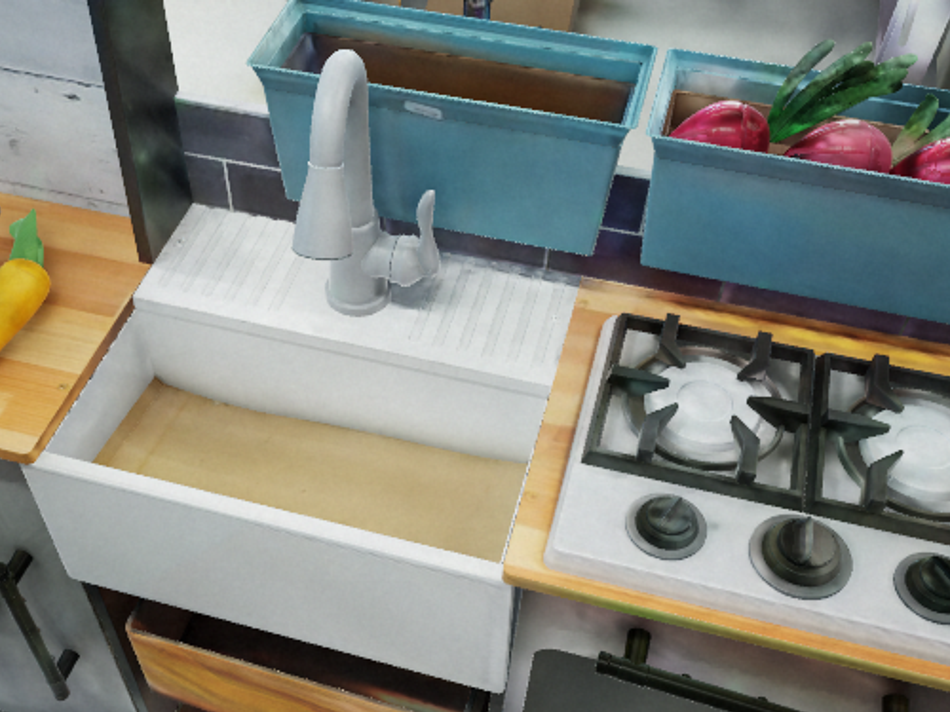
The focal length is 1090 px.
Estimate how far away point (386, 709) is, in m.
0.88
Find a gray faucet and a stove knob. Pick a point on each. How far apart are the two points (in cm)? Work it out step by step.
Gray faucet: at (327, 223), depth ≈ 64.5 cm
Stove knob: at (947, 591), depth ≈ 62.8 cm
Offset across the image ≈ 41.7 cm
Depth offset = 64.5 - 62.8 = 1.7 cm
Distance = √(offset across the image² + depth offset²) = √(41.7² + 1.7²) = 41.7 cm
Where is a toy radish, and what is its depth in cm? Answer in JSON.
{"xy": [823, 99], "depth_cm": 67.9}
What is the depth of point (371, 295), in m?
0.81
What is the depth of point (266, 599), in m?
0.79
